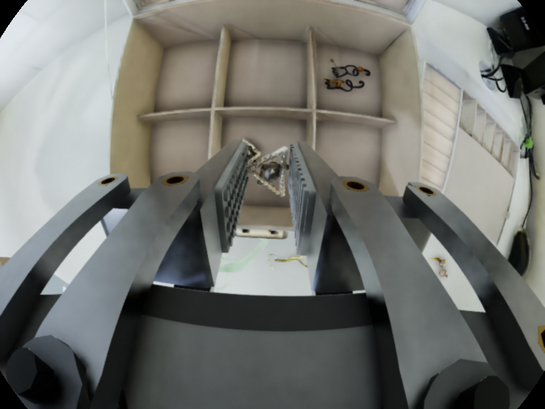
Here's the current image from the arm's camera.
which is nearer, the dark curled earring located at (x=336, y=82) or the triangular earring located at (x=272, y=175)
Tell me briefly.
Looks like the triangular earring.
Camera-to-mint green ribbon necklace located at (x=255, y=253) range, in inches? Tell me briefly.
Maybe 7.9in.
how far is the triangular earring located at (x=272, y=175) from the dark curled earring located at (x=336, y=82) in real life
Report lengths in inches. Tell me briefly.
Roughly 5.0in.
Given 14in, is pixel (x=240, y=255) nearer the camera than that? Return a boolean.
true
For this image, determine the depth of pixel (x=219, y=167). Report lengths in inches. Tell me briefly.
2.6in.
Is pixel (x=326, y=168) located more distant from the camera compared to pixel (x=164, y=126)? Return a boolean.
false
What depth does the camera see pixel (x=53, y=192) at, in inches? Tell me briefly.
Looks like 7.7in.
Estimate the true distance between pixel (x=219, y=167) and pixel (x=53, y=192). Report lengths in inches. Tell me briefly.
Looks like 12.4in.
